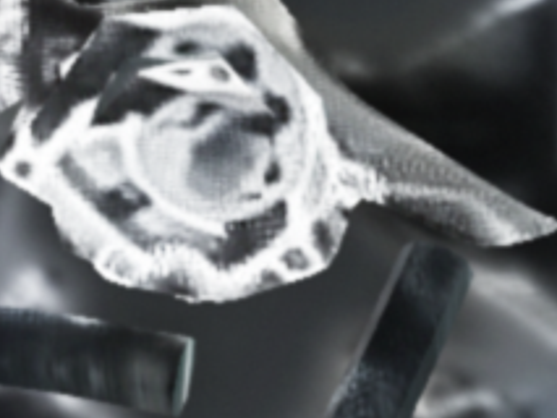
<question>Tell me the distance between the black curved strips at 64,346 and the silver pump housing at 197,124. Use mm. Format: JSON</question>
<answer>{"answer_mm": 81}</answer>
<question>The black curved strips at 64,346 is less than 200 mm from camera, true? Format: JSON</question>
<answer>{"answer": false}</answer>
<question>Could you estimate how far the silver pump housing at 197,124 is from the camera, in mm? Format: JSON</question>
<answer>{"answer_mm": 435}</answer>
